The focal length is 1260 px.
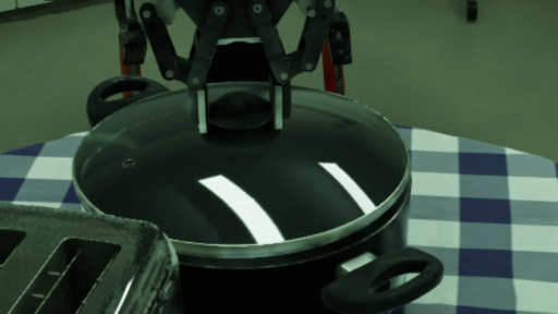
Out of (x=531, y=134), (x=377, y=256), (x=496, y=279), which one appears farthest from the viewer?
(x=531, y=134)

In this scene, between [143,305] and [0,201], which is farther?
[0,201]

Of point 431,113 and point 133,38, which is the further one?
point 431,113

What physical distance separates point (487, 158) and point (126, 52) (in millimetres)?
372

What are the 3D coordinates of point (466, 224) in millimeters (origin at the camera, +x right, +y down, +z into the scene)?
(159, 57, 1067)

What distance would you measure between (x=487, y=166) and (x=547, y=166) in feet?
0.18

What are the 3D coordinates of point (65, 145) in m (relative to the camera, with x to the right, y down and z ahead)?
(-0.203, -0.011, 1.199)

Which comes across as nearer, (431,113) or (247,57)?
(247,57)

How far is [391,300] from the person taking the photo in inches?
31.14

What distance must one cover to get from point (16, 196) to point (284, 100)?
332 millimetres

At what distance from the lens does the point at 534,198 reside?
3.613 feet

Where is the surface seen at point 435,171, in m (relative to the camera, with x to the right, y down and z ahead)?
(0.142, 0.013, 1.145)

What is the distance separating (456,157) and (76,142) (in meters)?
0.36

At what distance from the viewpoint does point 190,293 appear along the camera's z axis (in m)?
0.84

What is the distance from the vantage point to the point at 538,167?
1.15 m

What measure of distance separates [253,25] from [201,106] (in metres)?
0.07

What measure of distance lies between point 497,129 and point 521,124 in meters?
0.06

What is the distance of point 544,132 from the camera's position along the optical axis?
2772mm

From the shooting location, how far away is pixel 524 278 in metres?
1.00

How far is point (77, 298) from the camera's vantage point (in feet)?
2.45

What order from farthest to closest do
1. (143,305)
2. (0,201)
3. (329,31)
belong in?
(329,31) → (0,201) → (143,305)

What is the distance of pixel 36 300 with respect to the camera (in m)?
0.69

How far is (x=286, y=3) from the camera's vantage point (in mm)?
859
